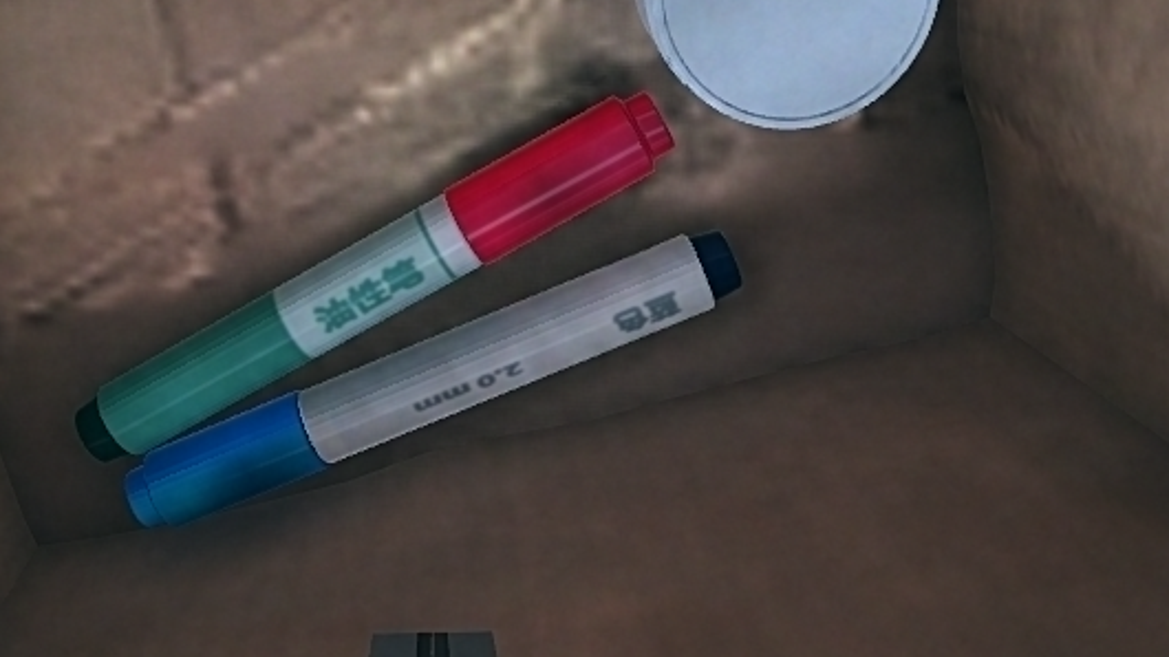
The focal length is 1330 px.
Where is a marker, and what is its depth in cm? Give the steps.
Location: (609, 309)
Edges: (307, 430), (734, 256)
Apparent size = √((734 − 307)² + (430 − 256)²) = 461 px
Real size ≈ 9.6 cm
Distance from the camera = focal length × real size / apparent size = 1330 × 9.6 / 461 = 27.7 cm
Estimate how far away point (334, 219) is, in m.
0.28
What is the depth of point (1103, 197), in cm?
23.0
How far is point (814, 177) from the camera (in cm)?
28.5
